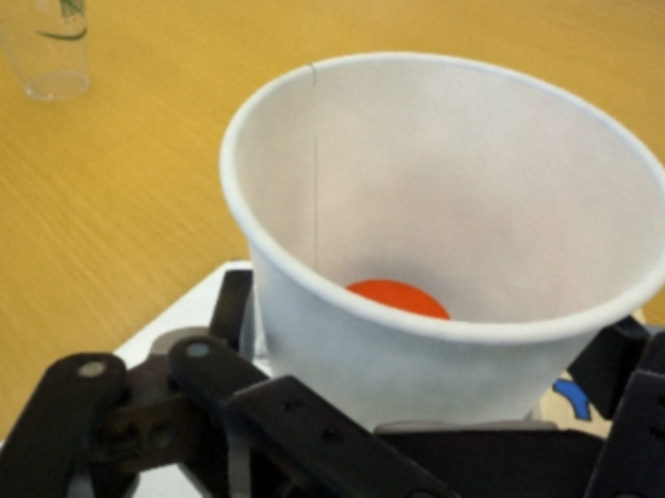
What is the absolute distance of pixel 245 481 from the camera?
9.7 centimetres

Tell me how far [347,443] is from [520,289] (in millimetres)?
96

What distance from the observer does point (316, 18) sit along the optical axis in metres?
0.613

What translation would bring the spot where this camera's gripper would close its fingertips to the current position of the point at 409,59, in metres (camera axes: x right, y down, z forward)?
(0.001, -0.057, -0.023)

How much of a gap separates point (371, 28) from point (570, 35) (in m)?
0.196

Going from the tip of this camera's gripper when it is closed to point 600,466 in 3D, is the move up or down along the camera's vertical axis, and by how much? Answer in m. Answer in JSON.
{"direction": "down", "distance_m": 0.019}

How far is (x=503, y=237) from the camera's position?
6.56 inches

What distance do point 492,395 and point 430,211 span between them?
77 mm

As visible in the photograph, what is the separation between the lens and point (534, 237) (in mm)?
158

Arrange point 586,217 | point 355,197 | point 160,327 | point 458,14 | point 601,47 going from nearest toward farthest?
point 586,217, point 355,197, point 160,327, point 601,47, point 458,14

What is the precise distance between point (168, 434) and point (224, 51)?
0.486 metres

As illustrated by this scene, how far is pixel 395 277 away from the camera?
7.53 inches

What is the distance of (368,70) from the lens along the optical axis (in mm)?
149

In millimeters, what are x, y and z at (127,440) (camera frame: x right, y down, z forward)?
(-38, 36, 111)

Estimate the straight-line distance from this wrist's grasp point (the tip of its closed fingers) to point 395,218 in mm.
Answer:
20

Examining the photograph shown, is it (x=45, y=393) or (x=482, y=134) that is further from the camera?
(x=482, y=134)

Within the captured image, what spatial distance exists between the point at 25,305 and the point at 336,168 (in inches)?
8.58

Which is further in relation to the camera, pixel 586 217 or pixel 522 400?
pixel 586 217

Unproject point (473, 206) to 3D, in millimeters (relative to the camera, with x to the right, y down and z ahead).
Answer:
(39, -12, 169)

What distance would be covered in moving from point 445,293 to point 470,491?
0.349ft

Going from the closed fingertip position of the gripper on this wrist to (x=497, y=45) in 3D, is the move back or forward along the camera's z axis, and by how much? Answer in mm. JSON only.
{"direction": "forward", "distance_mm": 403}

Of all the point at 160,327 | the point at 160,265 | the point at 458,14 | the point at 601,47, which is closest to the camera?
the point at 160,327

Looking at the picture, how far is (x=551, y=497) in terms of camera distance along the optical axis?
3.32 inches

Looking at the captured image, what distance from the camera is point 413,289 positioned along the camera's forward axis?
17.5 centimetres

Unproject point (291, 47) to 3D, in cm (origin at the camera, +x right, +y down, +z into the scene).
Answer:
(-3.8, -18.6, 55.6)

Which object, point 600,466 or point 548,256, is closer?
point 600,466

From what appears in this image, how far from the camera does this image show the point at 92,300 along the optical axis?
0.309 metres
